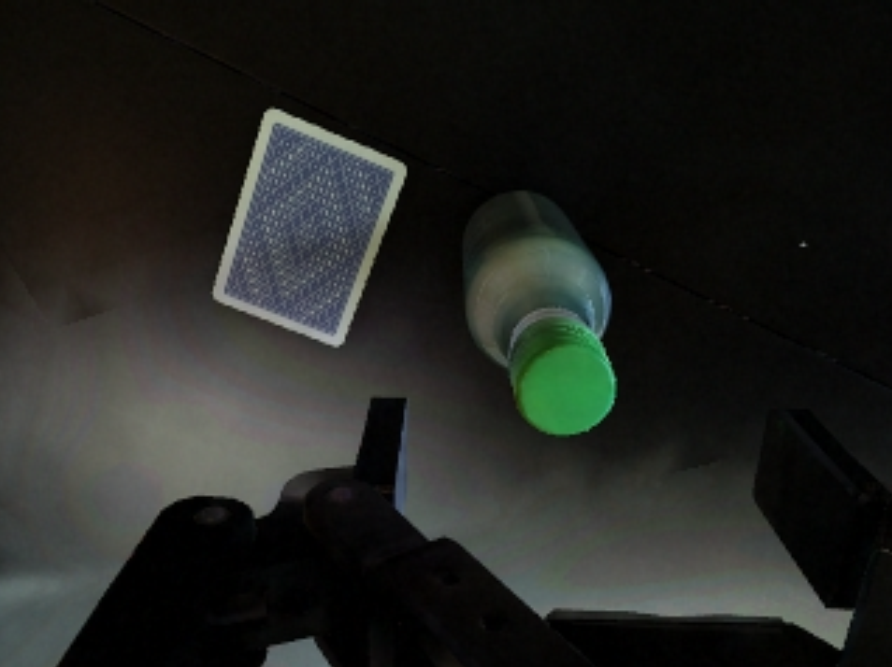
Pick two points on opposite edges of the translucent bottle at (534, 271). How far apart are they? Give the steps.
Real size ≈ 4.3 cm
Opposite edges: (462, 294), (591, 253)
Apparent size = √((591 − 462)² + (294 − 253)²) = 135 px
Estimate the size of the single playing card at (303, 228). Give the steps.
Real size ≈ 8.9 cm
Opposite edges: (269, 320), (339, 134)
Apparent size = √((339 − 269)² + (320 − 134)²) = 199 px
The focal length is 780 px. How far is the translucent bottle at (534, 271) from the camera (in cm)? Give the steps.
Depth = focal length × real size ÷ apparent size = 780 × 4.3 ÷ 135 = 24.8 cm
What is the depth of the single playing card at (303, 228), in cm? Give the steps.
Depth = focal length × real size ÷ apparent size = 780 × 8.9 ÷ 199 = 34.9 cm
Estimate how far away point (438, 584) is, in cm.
9.2
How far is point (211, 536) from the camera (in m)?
0.108
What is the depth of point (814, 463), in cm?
13.7
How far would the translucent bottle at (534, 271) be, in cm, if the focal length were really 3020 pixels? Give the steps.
Depth = focal length × real size ÷ apparent size = 3020 × 4.3 ÷ 135 = 96.2 cm
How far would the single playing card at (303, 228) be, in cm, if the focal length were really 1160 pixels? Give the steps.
Depth = focal length × real size ÷ apparent size = 1160 × 8.9 ÷ 199 = 51.9 cm
